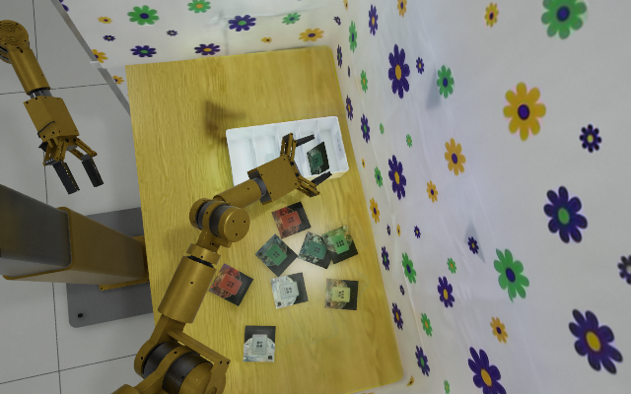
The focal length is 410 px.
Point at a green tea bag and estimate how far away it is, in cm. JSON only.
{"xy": [333, 239], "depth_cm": 113.5}
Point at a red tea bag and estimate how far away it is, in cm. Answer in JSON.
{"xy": [237, 284], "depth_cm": 107.5}
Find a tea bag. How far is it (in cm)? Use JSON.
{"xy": [340, 298], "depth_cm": 110.8}
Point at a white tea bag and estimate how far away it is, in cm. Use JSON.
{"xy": [297, 293], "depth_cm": 109.5}
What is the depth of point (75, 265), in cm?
102.5
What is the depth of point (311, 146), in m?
1.19
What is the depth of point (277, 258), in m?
1.10
